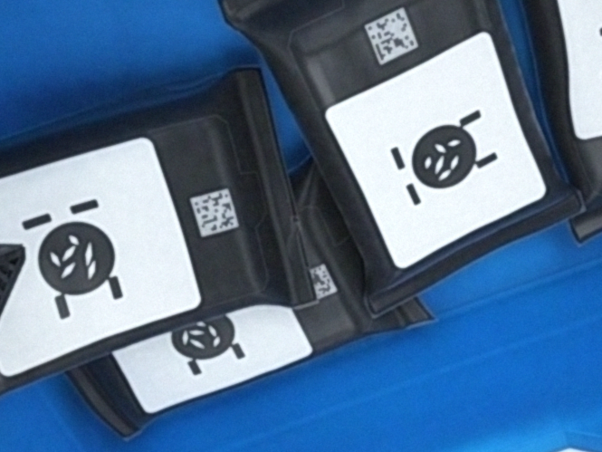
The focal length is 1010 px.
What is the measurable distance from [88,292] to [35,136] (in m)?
0.050

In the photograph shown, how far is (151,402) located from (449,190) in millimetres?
137

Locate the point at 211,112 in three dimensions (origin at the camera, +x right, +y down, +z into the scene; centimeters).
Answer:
(-2.8, -3.5, 31.4)

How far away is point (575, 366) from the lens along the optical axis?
37.1 cm

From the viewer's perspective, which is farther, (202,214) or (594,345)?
(594,345)

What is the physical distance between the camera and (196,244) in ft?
1.036

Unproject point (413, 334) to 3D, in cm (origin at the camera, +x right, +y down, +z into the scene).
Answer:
(4.5, 4.3, 40.3)

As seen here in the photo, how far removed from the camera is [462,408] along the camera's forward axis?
0.373 metres

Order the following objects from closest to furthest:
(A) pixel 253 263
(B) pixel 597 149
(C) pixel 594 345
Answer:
(A) pixel 253 263 → (B) pixel 597 149 → (C) pixel 594 345

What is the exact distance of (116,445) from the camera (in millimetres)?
405

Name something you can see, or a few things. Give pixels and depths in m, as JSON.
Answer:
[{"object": "black packet", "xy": [360, 43], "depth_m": 0.299}]

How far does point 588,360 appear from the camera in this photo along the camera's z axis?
1.215 ft

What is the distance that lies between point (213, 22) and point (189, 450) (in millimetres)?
168

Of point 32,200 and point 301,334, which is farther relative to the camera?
point 301,334

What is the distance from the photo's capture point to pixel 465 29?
0.302m

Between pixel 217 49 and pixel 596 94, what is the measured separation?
0.125 meters

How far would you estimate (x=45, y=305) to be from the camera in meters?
0.304

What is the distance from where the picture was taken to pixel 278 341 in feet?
1.203
